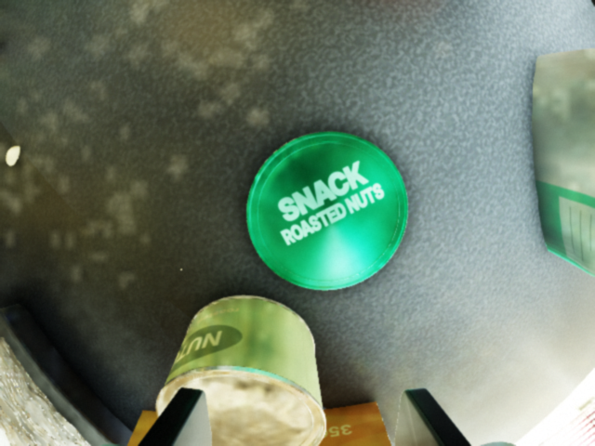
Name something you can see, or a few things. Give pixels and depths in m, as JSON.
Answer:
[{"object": "green lid", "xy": [329, 229], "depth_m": 0.162}]

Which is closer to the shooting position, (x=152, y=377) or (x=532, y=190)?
(x=532, y=190)

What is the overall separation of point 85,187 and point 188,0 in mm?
123

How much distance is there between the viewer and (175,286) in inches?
6.85

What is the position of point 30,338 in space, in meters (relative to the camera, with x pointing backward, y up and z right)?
(-0.163, -0.089, -0.205)

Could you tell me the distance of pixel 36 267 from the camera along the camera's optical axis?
16.7 centimetres

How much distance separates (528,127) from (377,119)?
10.8 centimetres

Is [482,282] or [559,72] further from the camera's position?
[482,282]

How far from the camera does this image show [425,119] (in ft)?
0.503

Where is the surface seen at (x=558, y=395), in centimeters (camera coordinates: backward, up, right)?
(-24.0, -21.2, 32.0)

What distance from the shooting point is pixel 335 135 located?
0.148m

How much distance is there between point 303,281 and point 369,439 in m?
0.125

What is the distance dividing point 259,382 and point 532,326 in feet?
0.760

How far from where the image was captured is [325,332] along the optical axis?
18.7 cm

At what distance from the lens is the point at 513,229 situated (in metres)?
0.174

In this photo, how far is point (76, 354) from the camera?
0.188 meters

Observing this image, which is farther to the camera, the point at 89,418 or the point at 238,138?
the point at 89,418

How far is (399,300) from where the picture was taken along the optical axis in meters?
0.183
